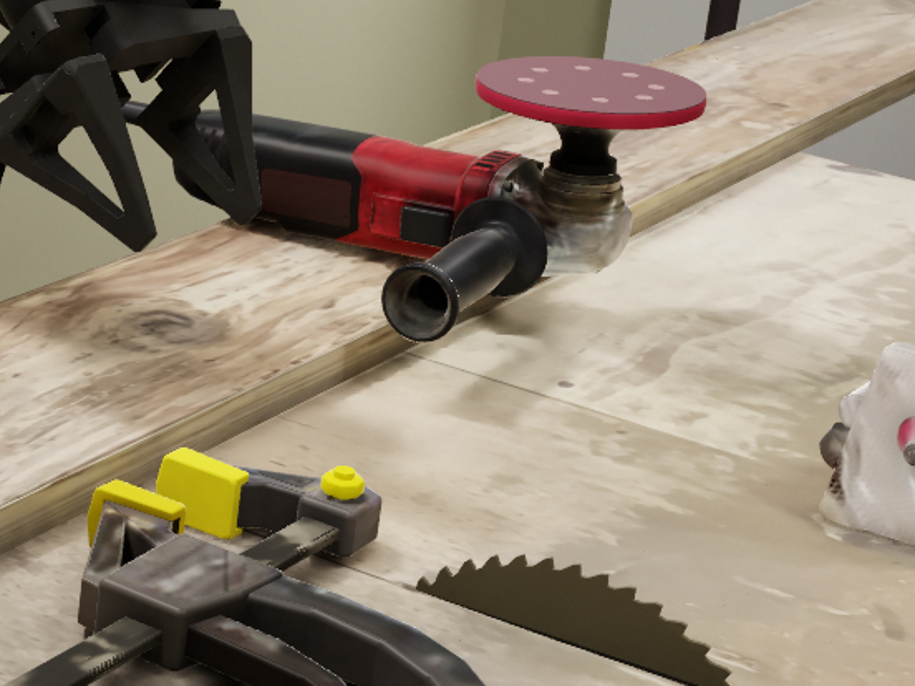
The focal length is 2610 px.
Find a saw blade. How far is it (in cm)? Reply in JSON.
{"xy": [516, 595], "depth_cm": 98.7}
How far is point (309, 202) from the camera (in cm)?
133.3
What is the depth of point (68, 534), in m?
1.023
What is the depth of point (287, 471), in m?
1.109
